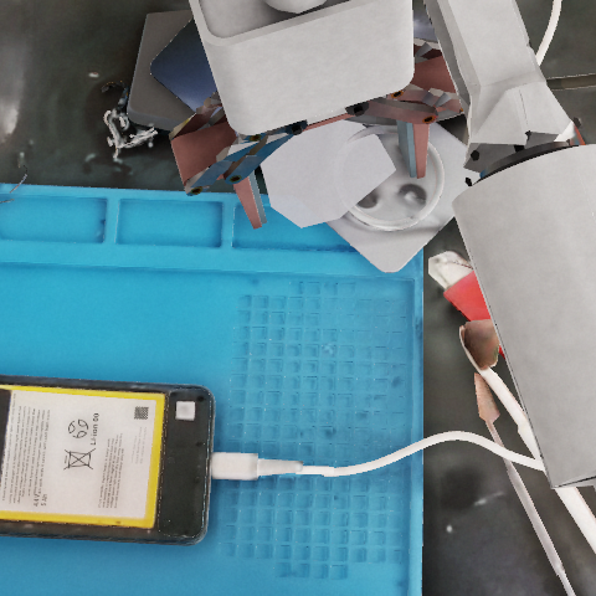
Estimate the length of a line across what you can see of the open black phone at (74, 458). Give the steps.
True size ~ 7.7 cm
Edges: (71, 540), (78, 378)
Apparent size = sqrt((78 - 71)**2 + (540 - 378)**2) = 162 px
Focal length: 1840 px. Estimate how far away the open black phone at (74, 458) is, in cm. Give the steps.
Distance from the camera = focal length * true size / apparent size = 1840 * 7.7 / 162 = 87.5 cm
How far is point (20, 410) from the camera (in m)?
0.85
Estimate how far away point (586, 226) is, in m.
0.55
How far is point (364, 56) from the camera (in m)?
0.76
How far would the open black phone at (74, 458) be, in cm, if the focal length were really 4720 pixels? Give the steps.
Distance from the camera = focal length * true size / apparent size = 4720 * 7.7 / 162 = 224.3 cm
